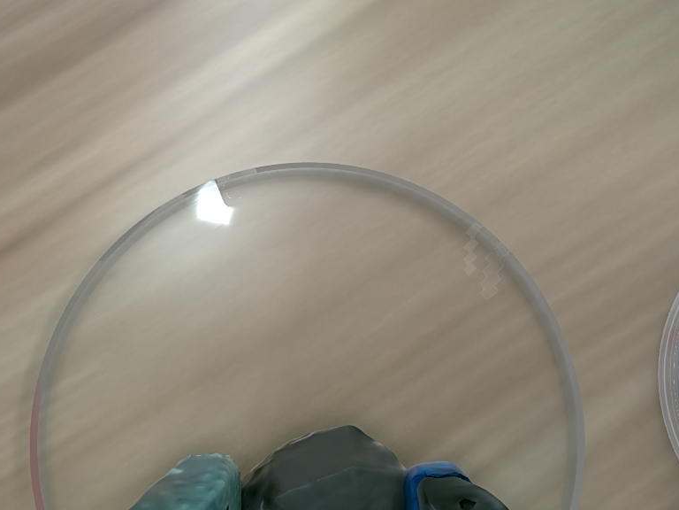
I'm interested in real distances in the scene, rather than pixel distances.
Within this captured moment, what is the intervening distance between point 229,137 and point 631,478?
93 millimetres

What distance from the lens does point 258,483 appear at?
0.12 meters

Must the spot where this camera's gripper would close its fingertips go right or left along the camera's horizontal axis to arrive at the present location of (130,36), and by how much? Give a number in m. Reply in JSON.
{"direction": "left", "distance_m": 0.037}

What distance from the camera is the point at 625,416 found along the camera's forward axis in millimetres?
147

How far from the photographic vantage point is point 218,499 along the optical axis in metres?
0.10

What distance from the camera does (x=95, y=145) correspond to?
0.15m

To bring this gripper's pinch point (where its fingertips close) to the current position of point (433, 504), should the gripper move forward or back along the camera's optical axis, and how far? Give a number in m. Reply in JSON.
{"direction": "back", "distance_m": 0.019}

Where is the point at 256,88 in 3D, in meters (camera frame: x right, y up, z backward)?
(-0.015, 0.030, -0.154)

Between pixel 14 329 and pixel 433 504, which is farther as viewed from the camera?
pixel 14 329

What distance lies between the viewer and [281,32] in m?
0.16

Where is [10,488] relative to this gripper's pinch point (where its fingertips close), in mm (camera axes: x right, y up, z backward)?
(-54, -7, -18)

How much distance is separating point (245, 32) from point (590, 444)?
0.316ft

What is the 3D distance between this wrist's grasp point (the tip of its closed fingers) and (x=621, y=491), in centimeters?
5.6

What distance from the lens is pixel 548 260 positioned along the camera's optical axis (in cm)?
15.1

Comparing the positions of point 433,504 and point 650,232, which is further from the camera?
point 650,232

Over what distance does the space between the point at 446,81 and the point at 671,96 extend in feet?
0.14

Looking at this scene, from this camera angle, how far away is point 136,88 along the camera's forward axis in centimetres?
15.3

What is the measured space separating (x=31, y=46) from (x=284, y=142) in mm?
50

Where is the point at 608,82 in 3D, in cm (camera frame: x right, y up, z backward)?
(5.0, 3.2, -15.7)

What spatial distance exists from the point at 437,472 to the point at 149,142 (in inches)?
3.13

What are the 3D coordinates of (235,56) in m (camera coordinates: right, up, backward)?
(-0.019, 0.037, -0.155)

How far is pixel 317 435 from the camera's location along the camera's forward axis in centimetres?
12.1

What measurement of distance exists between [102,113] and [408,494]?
8.8cm

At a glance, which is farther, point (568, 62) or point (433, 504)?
point (568, 62)

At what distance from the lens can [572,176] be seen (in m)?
0.15
